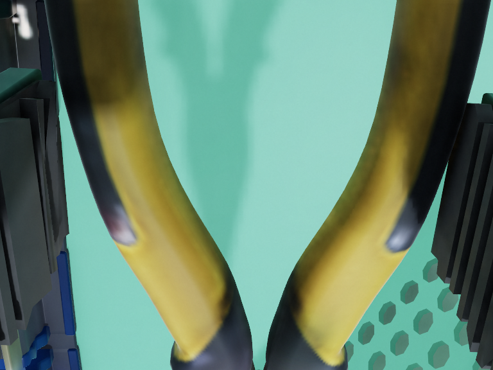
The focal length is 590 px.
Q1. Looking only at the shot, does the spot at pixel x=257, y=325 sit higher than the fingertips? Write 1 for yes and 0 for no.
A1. 0.

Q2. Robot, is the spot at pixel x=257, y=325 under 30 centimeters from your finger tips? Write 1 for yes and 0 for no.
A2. 1

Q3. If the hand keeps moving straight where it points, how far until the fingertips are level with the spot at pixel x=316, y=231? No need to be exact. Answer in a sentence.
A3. Moving straight along its axis, the tool tip reaches the level of the spot at pixel x=316, y=231 after 10 centimeters.

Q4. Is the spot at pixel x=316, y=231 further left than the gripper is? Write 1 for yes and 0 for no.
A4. 0

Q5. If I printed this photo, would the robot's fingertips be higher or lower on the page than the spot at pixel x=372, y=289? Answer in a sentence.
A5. In the photo, the robot's fingertips appear higher than the spot at pixel x=372, y=289.

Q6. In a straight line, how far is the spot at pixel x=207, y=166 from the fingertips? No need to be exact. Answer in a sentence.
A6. The distance separating the spot at pixel x=207, y=166 from the fingertips is 11 centimeters.

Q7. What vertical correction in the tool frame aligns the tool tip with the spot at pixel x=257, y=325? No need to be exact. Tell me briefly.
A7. Go 10 centimeters down.

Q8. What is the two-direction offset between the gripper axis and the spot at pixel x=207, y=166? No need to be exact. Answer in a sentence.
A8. It's 2 centimeters left and 4 centimeters down in the gripper's frame.

